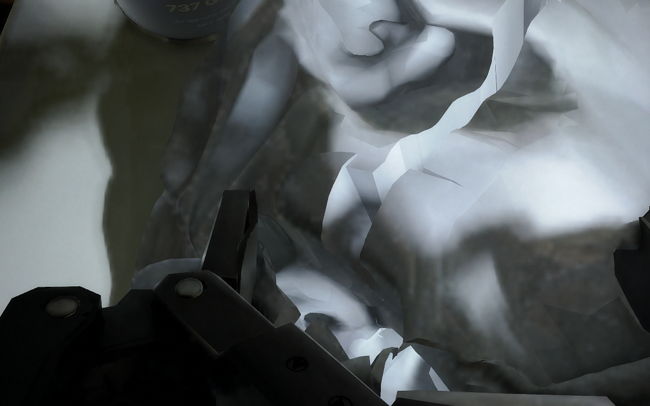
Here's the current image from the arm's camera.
Point (x=352, y=134) is at a depth of fifteen centimetres.
In this image, the depth of point (x=584, y=21) is roughly twenty-one centimetres.
Measured from the camera, point (x=615, y=51) is twenty-two centimetres away.
Of the two, point (x=108, y=209) and point (x=331, y=138), the farther is point (x=108, y=209).
The camera sees point (x=82, y=216) at a depth of thirty-eight centimetres.
